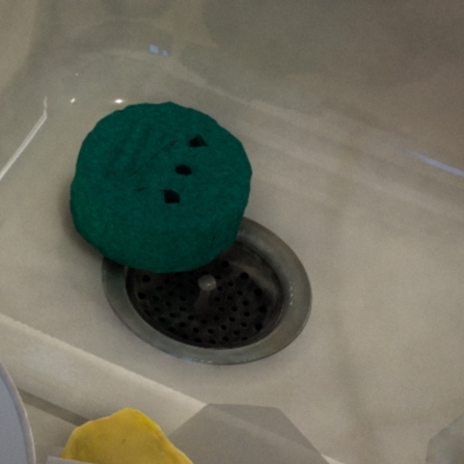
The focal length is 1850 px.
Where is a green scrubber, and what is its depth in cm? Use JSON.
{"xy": [142, 213], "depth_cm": 97.9}
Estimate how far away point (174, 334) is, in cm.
100.6
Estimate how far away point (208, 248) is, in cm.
99.9
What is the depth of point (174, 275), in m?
1.033
